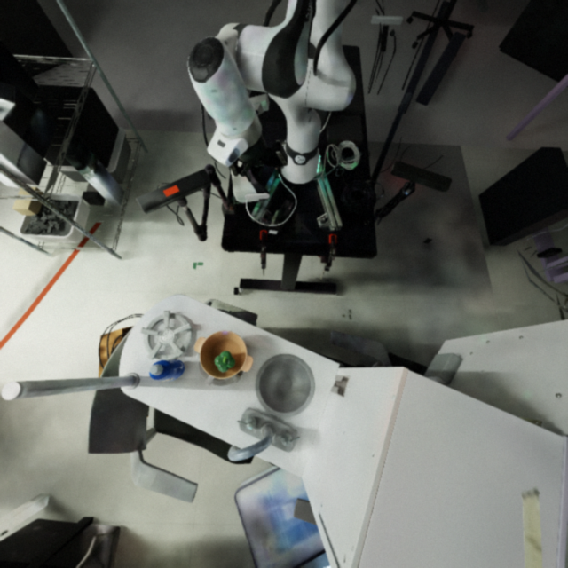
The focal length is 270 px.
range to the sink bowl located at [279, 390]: 0.80 m.
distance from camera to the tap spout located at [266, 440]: 0.57 m.
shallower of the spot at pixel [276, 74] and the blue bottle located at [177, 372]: The spot at pixel [276, 74].
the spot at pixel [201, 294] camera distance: 1.73 m.
